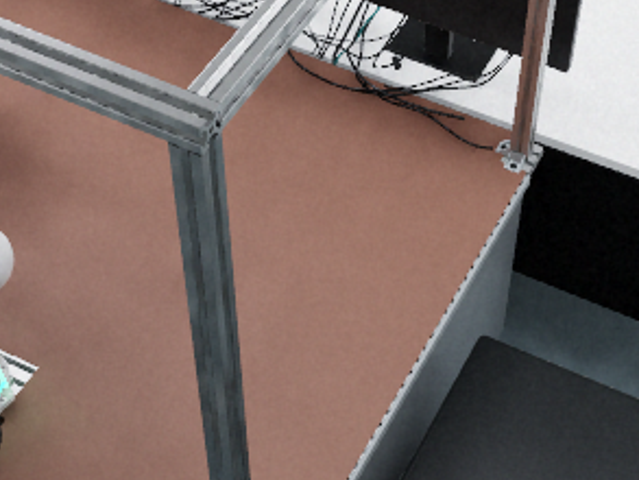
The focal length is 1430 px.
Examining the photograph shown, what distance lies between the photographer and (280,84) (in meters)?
3.043

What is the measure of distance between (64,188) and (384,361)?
74.3 cm

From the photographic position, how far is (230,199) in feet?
9.319

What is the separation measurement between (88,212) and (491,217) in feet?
2.569

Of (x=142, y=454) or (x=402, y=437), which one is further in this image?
(x=402, y=437)

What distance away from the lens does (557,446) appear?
2641mm

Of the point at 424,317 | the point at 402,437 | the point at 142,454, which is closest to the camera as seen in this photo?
the point at 142,454

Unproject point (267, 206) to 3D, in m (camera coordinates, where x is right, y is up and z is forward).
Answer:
(-0.102, 0.067, 2.829)

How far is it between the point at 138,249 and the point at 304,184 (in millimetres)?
350

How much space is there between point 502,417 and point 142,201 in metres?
0.813

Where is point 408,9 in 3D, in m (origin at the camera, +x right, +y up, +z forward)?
(0.187, 0.485, 2.993)

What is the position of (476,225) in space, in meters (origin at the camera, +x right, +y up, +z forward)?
(0.307, 0.027, 2.792)

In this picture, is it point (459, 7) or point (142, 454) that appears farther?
point (459, 7)

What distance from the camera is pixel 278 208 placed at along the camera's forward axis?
9.269 feet

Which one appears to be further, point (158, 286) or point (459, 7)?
point (459, 7)

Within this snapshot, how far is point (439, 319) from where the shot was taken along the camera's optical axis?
2652 mm

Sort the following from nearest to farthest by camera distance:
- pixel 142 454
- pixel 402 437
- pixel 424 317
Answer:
pixel 142 454
pixel 424 317
pixel 402 437

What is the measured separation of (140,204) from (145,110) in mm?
1430

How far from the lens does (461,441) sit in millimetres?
2650

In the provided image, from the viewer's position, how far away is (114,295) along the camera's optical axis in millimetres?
2697

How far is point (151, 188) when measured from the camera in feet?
9.384

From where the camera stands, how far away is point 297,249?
2759mm

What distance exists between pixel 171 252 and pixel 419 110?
609mm
